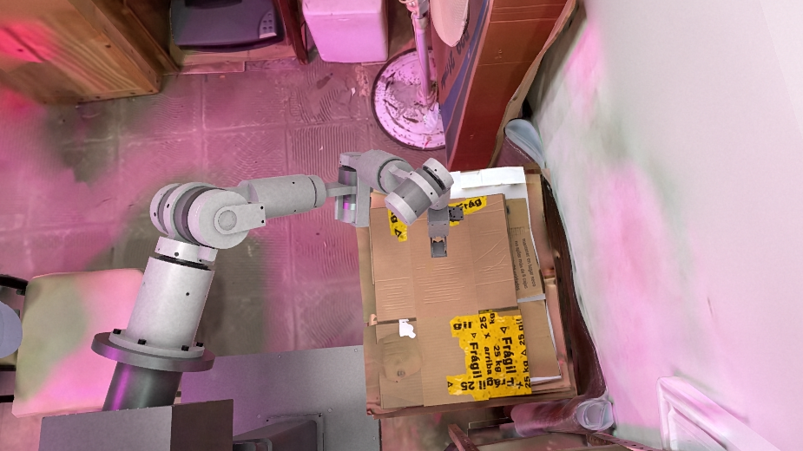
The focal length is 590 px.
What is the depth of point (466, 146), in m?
2.156
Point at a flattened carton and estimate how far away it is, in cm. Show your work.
Location: (398, 359)
Edge pixels: (364, 370), (420, 367)
Apparent size = √((420 − 364)² + (370 − 367)²) = 56 px
Physical size ≈ 14.1 cm
Distance from the camera = focal length × physical size / apparent size = 590 × 14.1 / 56 = 148.6 cm
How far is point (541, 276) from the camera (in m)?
1.502
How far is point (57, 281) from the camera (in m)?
1.904
